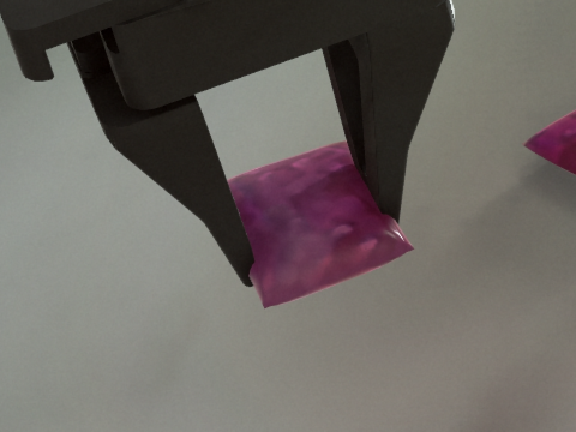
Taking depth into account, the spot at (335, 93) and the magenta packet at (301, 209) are 29 mm apart.
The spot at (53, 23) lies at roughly 535 mm from the camera.
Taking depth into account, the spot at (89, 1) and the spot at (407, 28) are 68 mm apart.
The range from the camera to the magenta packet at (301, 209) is 614 mm.
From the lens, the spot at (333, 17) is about 553 mm away.
